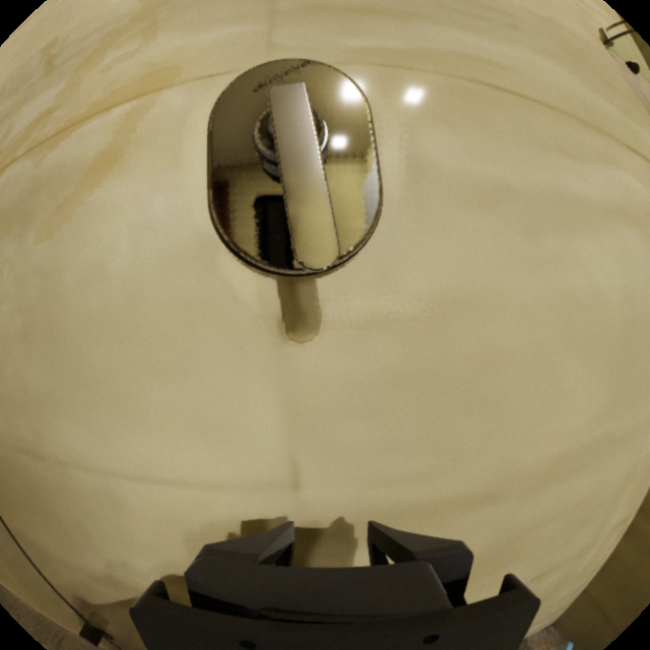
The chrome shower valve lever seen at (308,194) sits 4.6 inches from the camera.
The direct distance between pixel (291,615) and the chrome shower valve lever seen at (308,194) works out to 5.6 inches.
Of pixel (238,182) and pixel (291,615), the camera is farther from pixel (238,182).
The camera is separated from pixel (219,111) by 5.6 inches.
